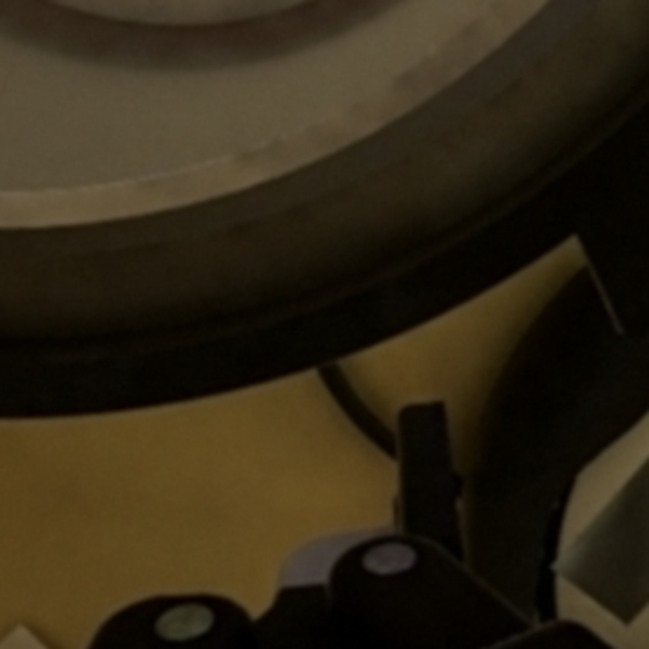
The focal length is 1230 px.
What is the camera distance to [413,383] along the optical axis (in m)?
0.424

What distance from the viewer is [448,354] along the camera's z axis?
0.420 m

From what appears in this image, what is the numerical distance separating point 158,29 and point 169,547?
199 millimetres

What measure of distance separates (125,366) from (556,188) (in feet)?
0.220

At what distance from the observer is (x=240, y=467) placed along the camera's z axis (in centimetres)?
43.7

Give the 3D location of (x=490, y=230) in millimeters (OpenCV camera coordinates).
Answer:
(24, -13, 174)

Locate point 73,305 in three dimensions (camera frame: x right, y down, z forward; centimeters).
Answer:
(-3.8, -0.3, 19.3)

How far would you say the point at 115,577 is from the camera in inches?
17.77

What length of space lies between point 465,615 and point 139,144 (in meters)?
0.121

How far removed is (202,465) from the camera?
43.7 cm

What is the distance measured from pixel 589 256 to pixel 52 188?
7.7 centimetres

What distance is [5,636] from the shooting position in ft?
1.509

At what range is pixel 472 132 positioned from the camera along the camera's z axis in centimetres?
18.2

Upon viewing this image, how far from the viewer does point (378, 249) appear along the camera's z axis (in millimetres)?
188
